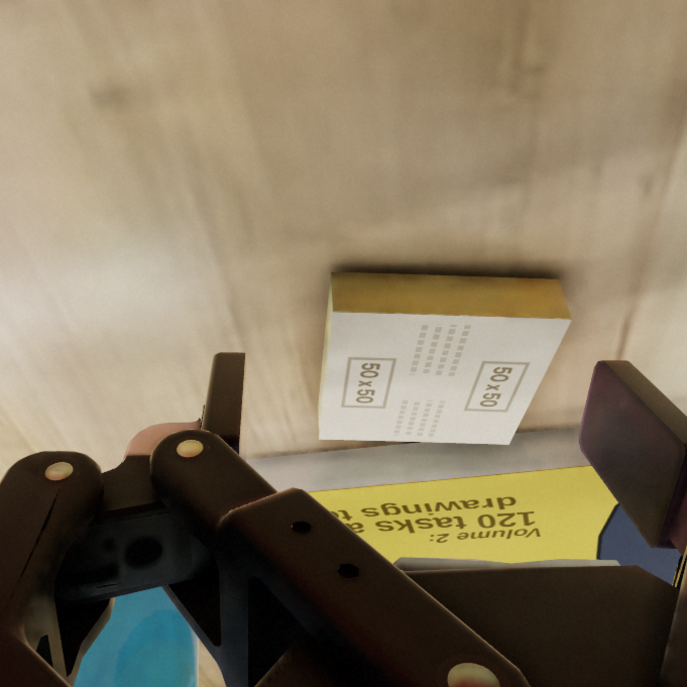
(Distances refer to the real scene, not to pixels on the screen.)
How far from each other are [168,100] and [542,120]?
0.07 m

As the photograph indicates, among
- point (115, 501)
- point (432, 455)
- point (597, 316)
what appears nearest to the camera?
point (115, 501)

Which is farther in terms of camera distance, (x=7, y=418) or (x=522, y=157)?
(x=7, y=418)

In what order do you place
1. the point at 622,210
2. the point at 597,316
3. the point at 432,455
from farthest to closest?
the point at 432,455, the point at 597,316, the point at 622,210

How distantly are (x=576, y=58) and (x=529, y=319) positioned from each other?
5.1 cm

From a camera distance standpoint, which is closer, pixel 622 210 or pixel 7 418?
pixel 622 210

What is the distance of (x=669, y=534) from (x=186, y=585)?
8.4cm

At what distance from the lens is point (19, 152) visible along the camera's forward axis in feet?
0.46

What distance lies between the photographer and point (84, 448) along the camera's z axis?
208mm

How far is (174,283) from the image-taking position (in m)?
0.16

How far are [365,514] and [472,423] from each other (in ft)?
0.15

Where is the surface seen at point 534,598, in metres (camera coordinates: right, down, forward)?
(0.023, 0.030, 0.089)

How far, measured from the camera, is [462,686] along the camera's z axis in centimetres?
6.7

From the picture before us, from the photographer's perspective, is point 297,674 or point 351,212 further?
point 351,212

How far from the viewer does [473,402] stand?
181 mm

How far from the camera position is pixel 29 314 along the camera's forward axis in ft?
0.56

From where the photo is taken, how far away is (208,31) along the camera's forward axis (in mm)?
125

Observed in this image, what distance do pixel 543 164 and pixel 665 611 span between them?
88 mm

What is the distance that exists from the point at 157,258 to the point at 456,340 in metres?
0.07

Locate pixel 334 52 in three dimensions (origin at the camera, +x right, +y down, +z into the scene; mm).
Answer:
(-2, -49, 129)

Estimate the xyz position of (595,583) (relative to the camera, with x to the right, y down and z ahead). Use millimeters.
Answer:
(31, 30, 92)

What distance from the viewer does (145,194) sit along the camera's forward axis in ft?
0.48

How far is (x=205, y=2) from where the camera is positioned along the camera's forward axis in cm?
12.1
